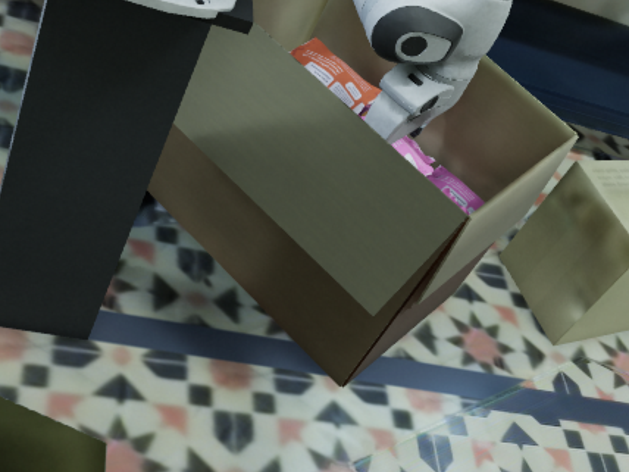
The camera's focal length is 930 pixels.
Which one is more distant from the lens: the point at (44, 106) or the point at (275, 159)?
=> The point at (275, 159).
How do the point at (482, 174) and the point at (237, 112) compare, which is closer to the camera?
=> The point at (237, 112).
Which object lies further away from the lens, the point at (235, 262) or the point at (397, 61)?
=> The point at (235, 262).
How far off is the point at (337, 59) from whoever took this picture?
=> 1.400 m.
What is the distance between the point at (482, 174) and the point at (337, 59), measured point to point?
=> 0.278 m.
